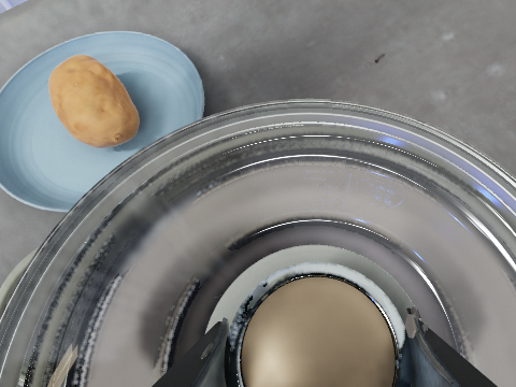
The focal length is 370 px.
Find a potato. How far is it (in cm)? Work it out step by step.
Position in the image: (83, 109)
Edges: (63, 61), (119, 145)
Size in the image = √((119 - 63)² + (145 - 61)²) = 101 px
True size ≈ 8.5 cm
Distance = focal length × true size / size in the image = 370 × 8.5 / 101 = 31.1 cm
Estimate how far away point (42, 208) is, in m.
0.29
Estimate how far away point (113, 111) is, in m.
0.31
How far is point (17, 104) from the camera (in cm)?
35.4
